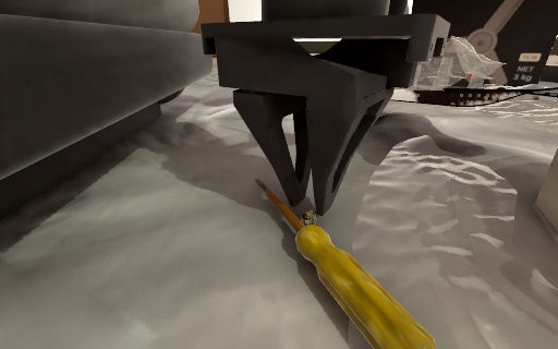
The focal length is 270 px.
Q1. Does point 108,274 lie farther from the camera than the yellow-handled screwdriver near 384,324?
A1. yep

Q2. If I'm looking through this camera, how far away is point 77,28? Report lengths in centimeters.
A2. 16.2 cm.

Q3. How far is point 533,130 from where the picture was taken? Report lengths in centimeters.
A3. I'd say 34.3 cm.

